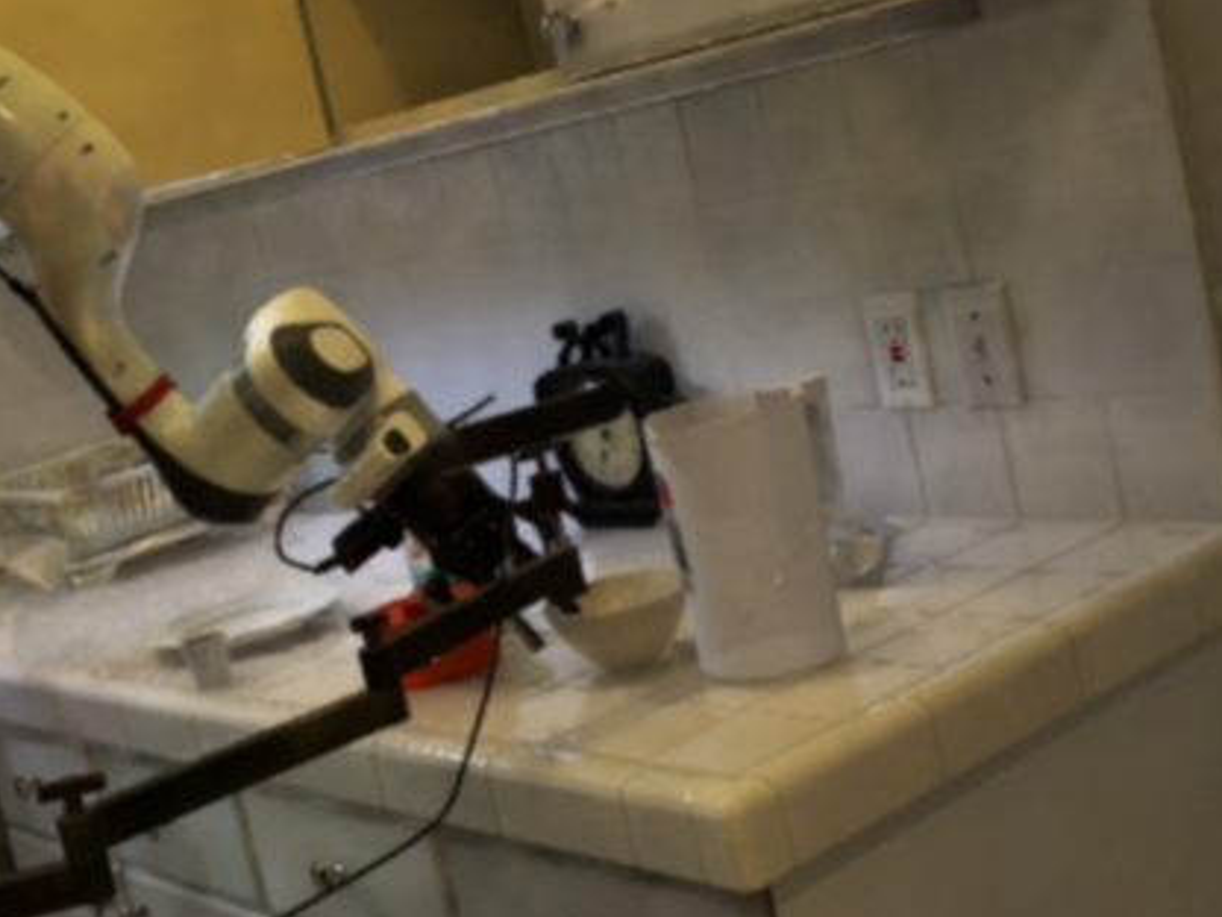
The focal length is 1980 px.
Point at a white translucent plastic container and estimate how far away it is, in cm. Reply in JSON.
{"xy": [765, 627], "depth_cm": 149.7}
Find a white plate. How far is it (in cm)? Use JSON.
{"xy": [274, 615], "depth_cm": 213.8}
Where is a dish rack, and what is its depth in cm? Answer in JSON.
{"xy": [118, 504], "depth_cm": 269.5}
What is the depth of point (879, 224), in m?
1.860
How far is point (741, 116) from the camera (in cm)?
196.9
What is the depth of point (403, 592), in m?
2.143
